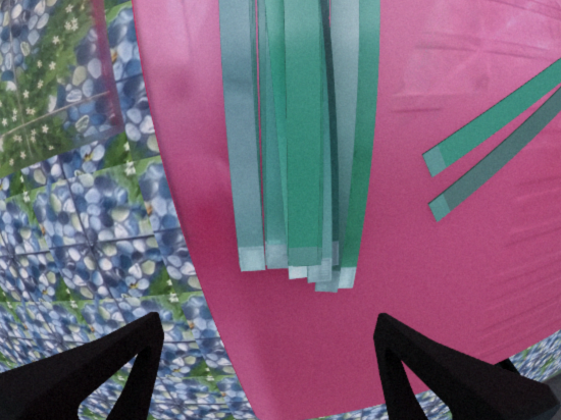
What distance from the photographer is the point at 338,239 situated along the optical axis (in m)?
0.19

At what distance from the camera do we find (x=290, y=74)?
0.476ft

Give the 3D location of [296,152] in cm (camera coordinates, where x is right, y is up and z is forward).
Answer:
(0.9, 3.1, 16.1)

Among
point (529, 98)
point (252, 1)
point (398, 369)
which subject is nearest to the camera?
point (398, 369)

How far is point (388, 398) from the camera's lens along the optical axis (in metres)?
0.09

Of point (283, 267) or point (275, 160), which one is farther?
point (283, 267)

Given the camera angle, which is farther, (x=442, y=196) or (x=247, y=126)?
(x=442, y=196)

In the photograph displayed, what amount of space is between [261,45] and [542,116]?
0.725ft

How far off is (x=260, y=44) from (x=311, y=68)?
32 millimetres

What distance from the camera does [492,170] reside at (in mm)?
184

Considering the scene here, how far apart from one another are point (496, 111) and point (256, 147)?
0.17 m

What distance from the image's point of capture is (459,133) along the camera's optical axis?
0.570 feet

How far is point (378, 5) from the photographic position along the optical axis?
143 millimetres

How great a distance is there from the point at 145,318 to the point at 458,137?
207 mm

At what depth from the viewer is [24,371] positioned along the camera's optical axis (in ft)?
0.16

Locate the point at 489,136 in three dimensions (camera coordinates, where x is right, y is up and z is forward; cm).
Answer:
(14.9, 5.3, 17.5)

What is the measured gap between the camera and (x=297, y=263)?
0.611 ft
